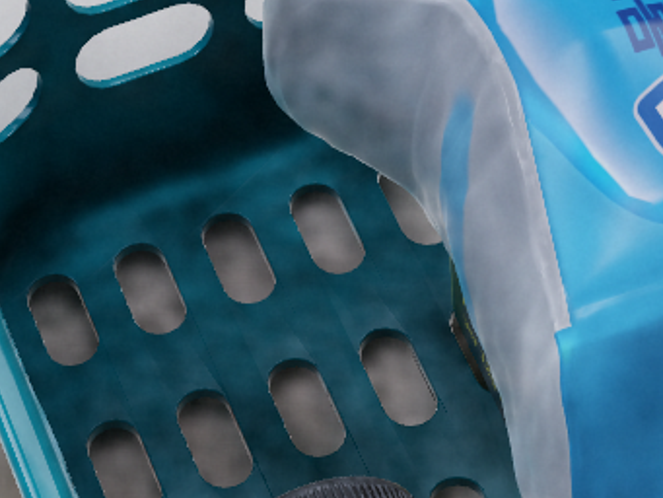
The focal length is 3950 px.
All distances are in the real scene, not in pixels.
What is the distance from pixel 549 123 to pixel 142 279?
14.2 centimetres

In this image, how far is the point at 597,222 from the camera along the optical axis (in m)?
0.616

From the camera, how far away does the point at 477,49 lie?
641 mm

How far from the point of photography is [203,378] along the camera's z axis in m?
0.729

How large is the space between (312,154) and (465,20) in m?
0.120

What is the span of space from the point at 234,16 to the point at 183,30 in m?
0.043

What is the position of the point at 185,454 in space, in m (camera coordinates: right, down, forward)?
(-0.027, 0.037, 0.718)

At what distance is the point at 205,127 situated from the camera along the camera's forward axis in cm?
76.2

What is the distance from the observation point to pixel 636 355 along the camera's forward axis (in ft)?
1.994

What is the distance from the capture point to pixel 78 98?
0.743 m

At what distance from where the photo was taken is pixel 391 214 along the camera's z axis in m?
0.751

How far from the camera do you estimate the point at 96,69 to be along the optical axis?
2.563 ft

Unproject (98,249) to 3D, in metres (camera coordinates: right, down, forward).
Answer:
(-0.044, 0.000, 0.748)

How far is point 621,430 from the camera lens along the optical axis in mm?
610

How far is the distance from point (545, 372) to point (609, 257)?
20mm

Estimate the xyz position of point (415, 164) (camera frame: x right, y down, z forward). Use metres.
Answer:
(0.014, -0.014, 0.671)

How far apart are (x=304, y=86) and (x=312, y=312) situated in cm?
7.2

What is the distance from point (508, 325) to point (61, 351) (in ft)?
0.440
